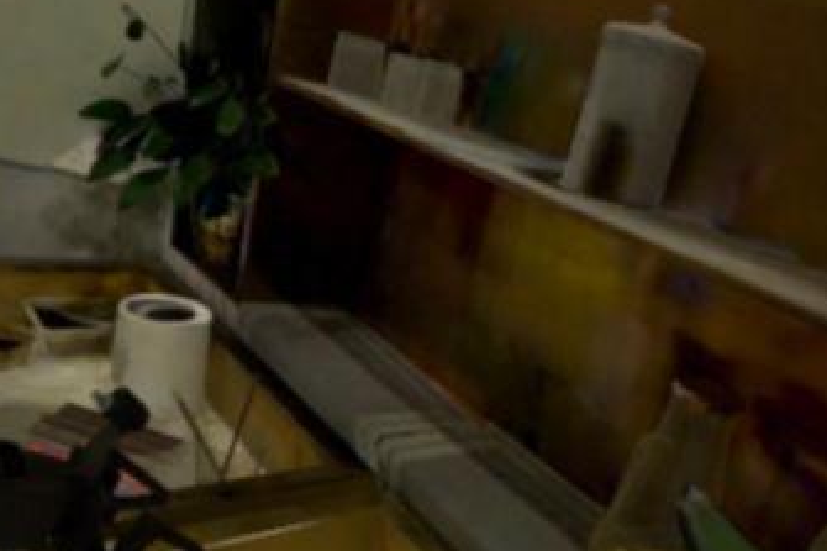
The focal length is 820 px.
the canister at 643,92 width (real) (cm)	10.2
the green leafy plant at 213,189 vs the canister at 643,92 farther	green leafy plant
